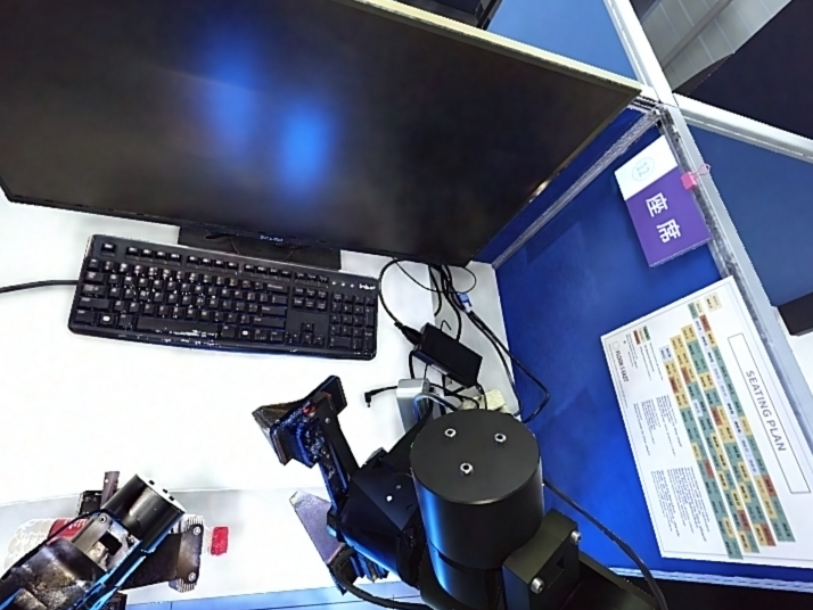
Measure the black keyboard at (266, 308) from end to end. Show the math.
Physical size ≈ 44.2 cm
Endpoints: (77, 282), (377, 324)
Size in pixels = √((377 - 77)² + (324 - 282)²) = 303 px
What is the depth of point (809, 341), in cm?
131.1
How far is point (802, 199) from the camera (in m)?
0.871
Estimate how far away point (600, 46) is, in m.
0.781
